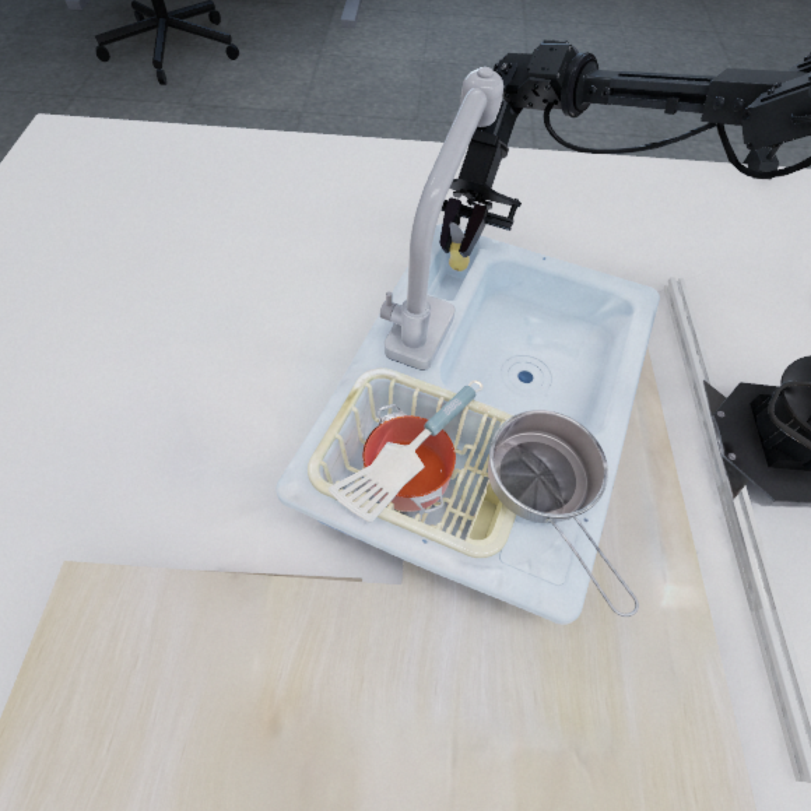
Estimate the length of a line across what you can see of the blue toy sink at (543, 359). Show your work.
True size ≈ 27.4 cm
Edge pixels: (393, 290), (633, 401)
Size in the image = √((633 - 393)² + (401 - 290)²) = 264 px
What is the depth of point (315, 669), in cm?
44.9
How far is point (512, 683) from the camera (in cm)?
44.7
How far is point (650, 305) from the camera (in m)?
0.549
